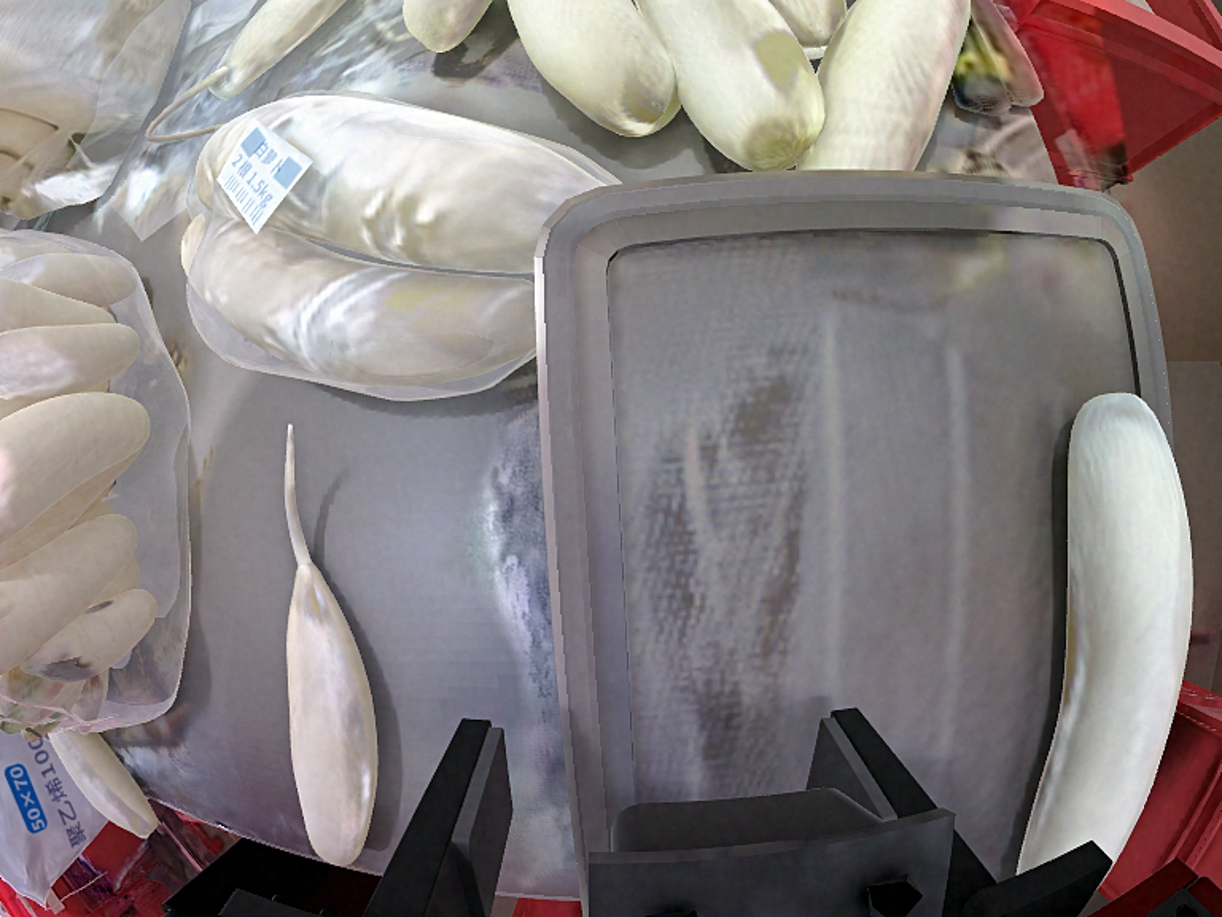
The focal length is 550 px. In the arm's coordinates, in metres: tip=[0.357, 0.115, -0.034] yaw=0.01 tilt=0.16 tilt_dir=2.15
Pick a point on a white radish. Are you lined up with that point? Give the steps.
White radish: at (317, 728)
Going straight down, the gripper lands at: (663, 690)
Offset right in the image ≈ -0.175 m
Offset up in the image ≈ -0.066 m
Image right, in the arm's axes = (cos(yaw), sin(yaw)) = (cos(0.01), sin(0.01)) = (1.000, 0.010)
Image up, in the arm's axes = (-sin(yaw), cos(yaw)) = (-0.010, 1.000)
Move = offset right × image right + offset up × image up = -0.175 × (1.000, 0.010) + (-0.066) × (-0.010, 1.000) = (-0.174, -0.068) m
New position = tip + move = (0.357, 0.115) + (-0.174, -0.068) = (0.183, 0.047) m
Length of the move = √((-0.174)² + (-0.068)²) = 0.187 m
Lined up (within 0.02 m)? 0.187 ≥ 0.02, so no
